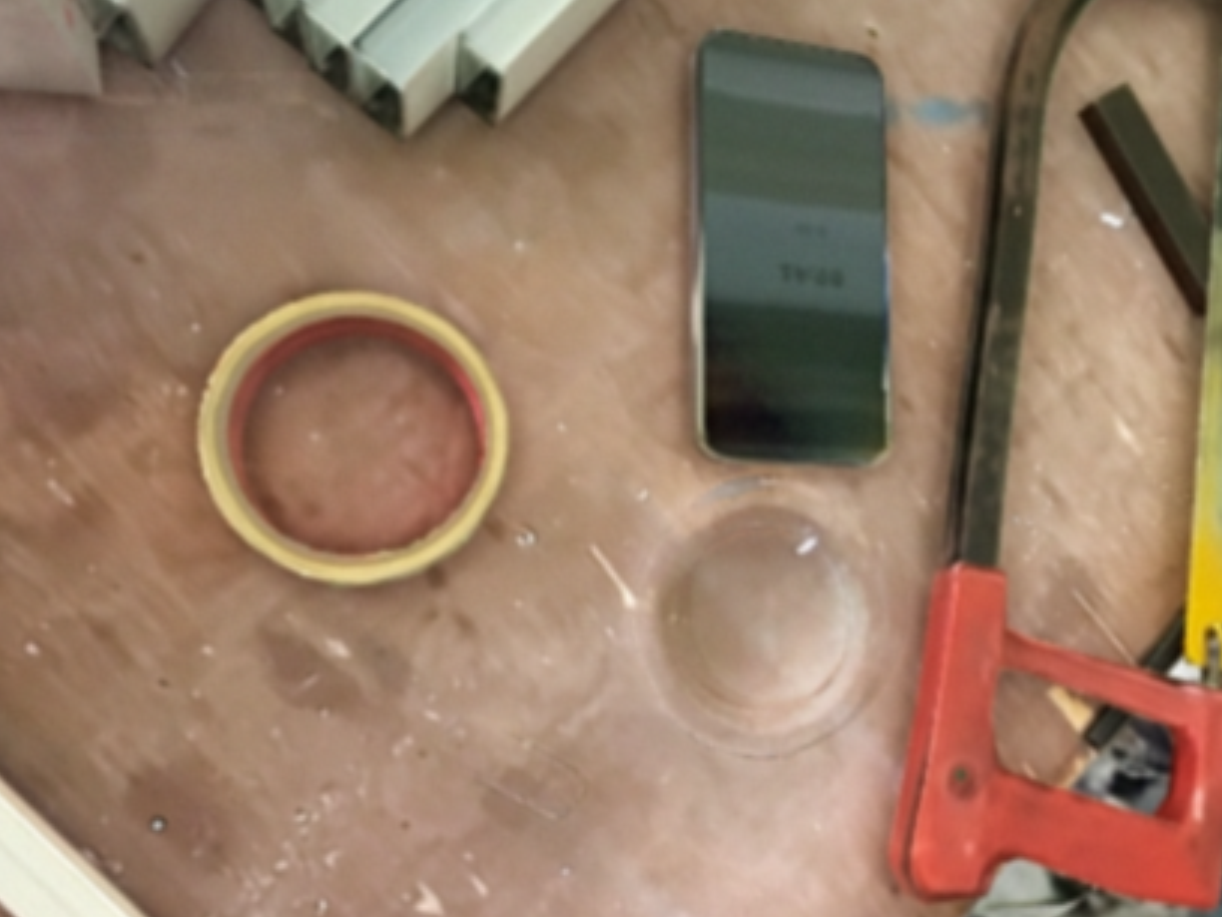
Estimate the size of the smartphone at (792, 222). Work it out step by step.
Real size ≈ 16.8 cm
Opposite edges: (792, 42), (792, 467)
Size in pixels = 467 - 42 = 425 px
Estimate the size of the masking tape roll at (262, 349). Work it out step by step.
Real size ≈ 9.1 cm
Opposite edges: (215, 367), (491, 505)
Size in pixels = sqrt((491 - 215)^2 + (505 - 367)^2) = 309 px
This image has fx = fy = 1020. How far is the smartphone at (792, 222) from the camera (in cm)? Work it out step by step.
Depth = focal length * real size / size in pixels = 1020 * 16.8 / 425 = 40.3 cm
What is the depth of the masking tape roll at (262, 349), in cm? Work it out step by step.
Depth = focal length * real size / size in pixels = 1020 * 9.1 / 309 = 30.0 cm
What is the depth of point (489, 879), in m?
0.34
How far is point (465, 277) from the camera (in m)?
0.36
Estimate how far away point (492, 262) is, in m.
0.36
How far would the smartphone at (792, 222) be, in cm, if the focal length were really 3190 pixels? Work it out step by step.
Depth = focal length * real size / size in pixels = 3190 * 16.8 / 425 = 126.1 cm
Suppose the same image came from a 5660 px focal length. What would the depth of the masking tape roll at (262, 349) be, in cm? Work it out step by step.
Depth = focal length * real size / size in pixels = 5660 * 9.1 / 309 = 166.7 cm
